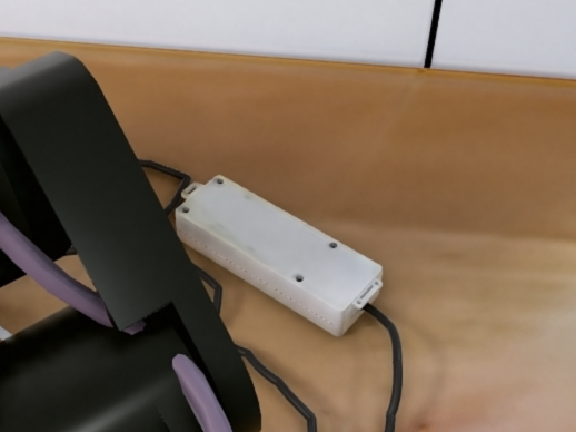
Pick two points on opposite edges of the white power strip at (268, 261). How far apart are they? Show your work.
True size ≈ 6.0 cm
Edge pixels: (254, 285), (295, 217)
Size in the image = √((295 − 254)² + (285 − 217)²) = 79 px
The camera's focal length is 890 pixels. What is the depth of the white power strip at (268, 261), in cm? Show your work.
Distance from the camera = focal length × true size ÷ size in the image = 890 × 6.0 ÷ 79 = 67.6 cm
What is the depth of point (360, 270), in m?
0.631
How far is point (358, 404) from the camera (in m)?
0.596
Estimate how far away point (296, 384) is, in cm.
60.6
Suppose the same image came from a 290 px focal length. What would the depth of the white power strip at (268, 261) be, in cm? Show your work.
Distance from the camera = focal length × true size ÷ size in the image = 290 × 6.0 ÷ 79 = 22.0 cm
